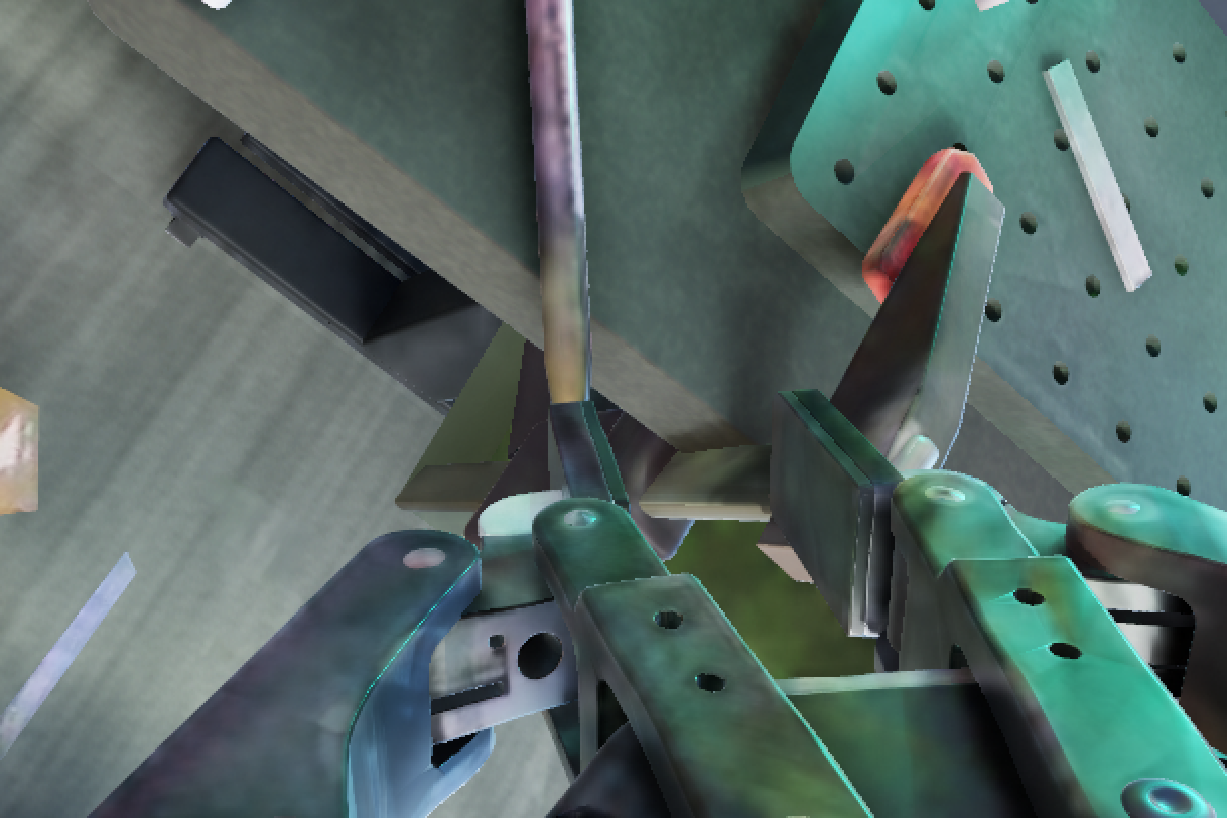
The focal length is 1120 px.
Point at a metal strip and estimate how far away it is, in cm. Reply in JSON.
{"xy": [1062, 101], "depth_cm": 26.5}
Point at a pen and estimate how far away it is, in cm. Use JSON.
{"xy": [561, 73], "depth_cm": 21.3}
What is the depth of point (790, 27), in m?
0.252
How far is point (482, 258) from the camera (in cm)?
22.0
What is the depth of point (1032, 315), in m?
0.259
